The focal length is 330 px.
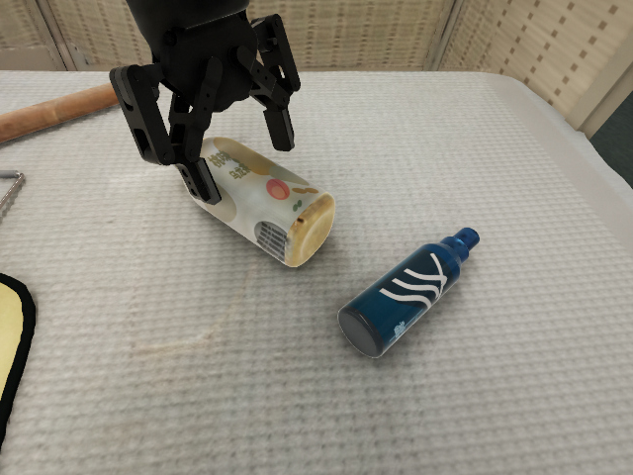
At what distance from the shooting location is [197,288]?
0.273 metres

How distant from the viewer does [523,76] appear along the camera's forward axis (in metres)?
0.568

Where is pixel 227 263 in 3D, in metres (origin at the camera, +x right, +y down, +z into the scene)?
(-0.079, 0.023, 0.291)

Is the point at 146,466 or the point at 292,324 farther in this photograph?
the point at 292,324

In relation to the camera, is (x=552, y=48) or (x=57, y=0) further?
(x=57, y=0)

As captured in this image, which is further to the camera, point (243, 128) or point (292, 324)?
point (243, 128)

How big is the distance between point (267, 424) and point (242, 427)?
0.64 inches

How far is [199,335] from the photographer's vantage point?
248 millimetres

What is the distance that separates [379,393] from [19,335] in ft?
0.868

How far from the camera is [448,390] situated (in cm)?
24.4

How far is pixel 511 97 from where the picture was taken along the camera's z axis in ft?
1.718

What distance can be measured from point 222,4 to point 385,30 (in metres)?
0.679

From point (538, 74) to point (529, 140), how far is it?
0.165 meters

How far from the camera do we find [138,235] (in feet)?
0.984

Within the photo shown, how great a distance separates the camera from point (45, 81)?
0.444 meters

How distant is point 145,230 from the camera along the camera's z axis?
0.304 metres

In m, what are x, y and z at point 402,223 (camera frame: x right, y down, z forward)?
(0.085, -0.014, 0.341)
